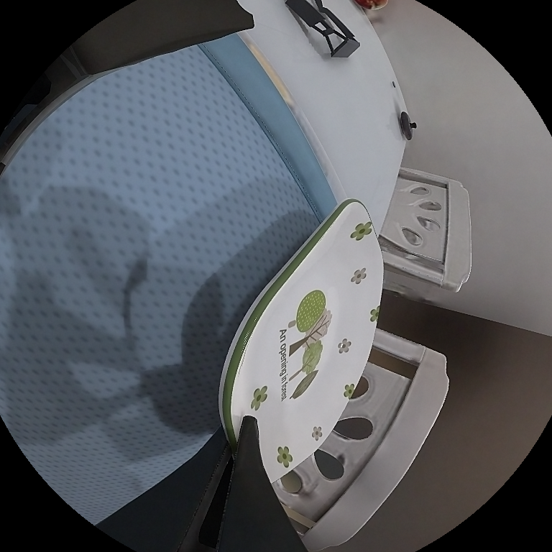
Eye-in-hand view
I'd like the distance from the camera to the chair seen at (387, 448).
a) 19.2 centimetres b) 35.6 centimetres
a
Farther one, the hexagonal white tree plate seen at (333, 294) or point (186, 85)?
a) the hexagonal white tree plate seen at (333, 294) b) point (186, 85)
a
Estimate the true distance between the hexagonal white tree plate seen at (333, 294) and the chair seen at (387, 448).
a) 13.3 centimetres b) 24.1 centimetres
b
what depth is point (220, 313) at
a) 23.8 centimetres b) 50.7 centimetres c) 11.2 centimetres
c
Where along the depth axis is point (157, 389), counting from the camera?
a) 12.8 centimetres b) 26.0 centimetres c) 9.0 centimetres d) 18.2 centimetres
c
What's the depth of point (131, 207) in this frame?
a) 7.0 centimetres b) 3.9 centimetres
a
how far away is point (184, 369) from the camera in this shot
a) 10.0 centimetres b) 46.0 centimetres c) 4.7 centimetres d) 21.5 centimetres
a
